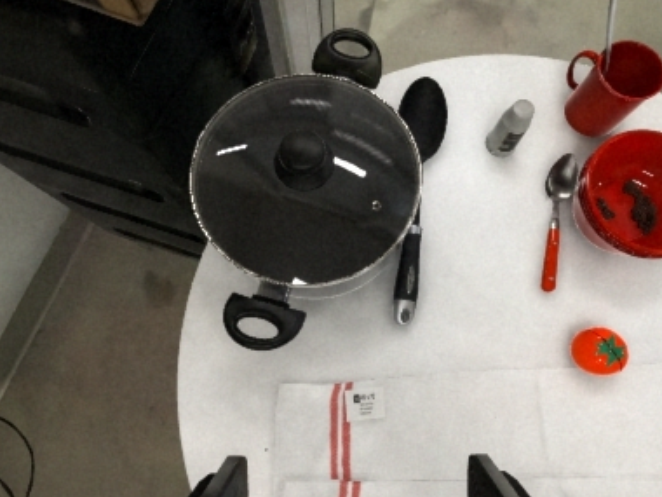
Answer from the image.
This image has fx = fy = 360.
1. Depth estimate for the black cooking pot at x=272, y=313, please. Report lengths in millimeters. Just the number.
356
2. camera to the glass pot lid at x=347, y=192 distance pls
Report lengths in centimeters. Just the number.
37
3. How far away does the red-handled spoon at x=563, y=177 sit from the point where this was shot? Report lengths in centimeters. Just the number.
51
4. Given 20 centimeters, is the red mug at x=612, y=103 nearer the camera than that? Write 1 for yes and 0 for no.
0
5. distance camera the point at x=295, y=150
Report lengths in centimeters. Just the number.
36
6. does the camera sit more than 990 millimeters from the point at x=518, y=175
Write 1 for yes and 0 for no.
0
